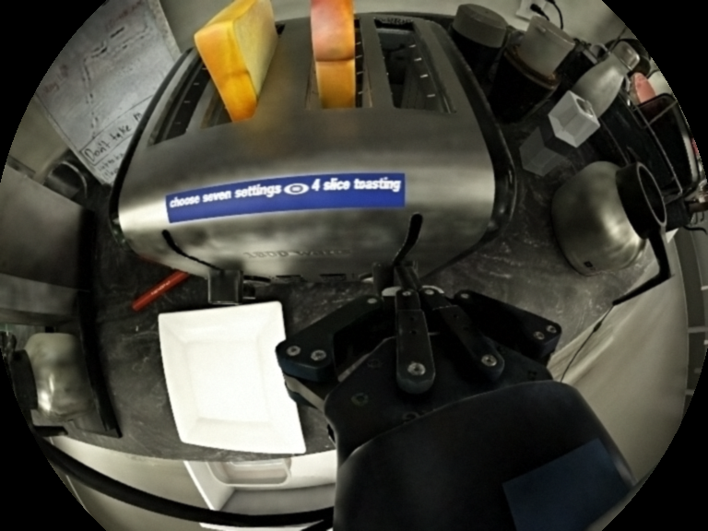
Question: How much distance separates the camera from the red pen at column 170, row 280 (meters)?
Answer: 0.271 metres

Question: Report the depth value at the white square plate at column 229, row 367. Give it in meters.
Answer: 0.254 metres

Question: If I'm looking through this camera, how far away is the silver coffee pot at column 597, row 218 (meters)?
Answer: 0.205 metres

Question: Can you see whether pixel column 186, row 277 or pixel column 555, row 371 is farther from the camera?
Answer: pixel column 555, row 371

